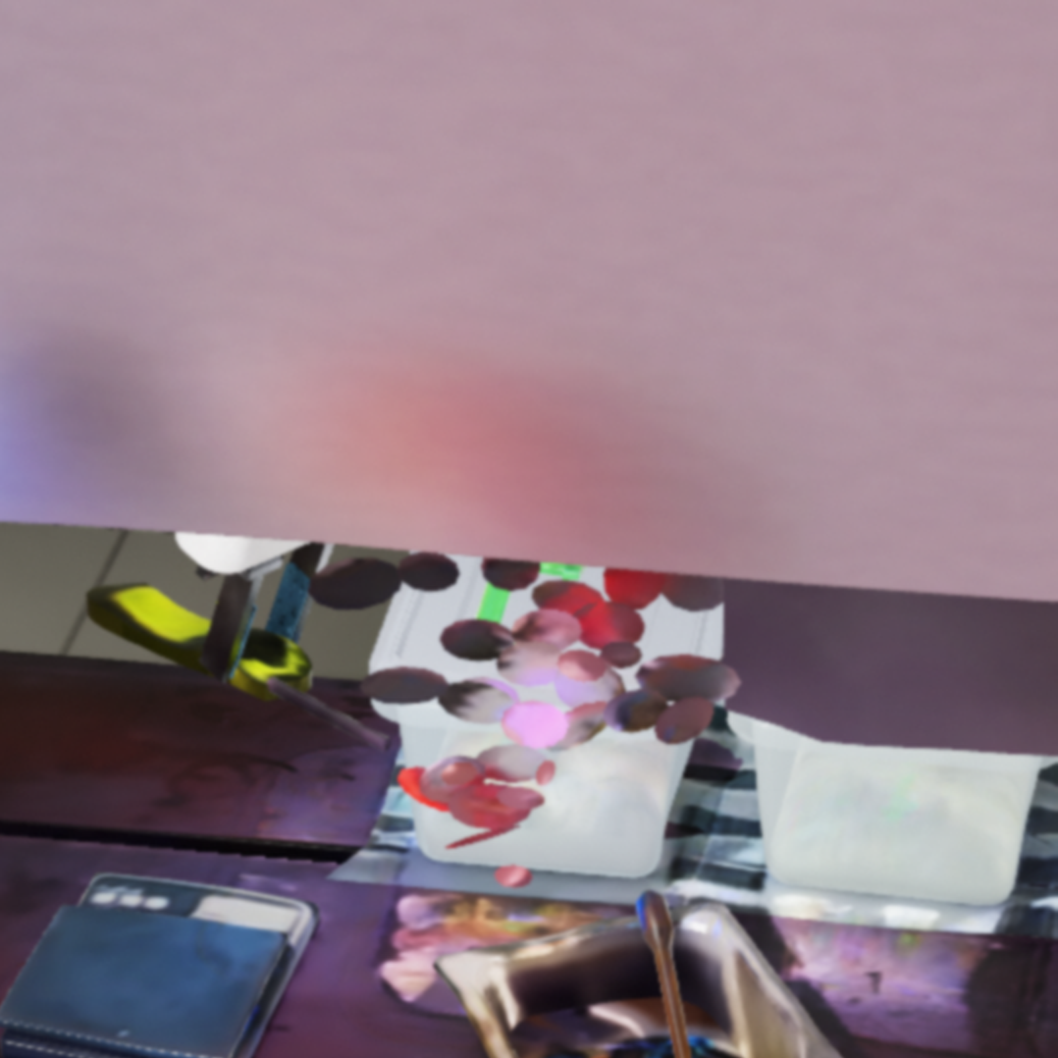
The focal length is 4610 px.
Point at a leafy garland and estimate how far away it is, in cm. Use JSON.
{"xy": [353, 573], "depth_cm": 194.2}
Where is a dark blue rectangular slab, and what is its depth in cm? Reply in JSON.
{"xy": [198, 957], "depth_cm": 244.7}
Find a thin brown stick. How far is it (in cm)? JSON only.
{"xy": [661, 936], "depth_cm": 238.2}
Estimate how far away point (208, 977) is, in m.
2.430
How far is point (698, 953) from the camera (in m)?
2.406
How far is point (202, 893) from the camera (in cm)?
252.6
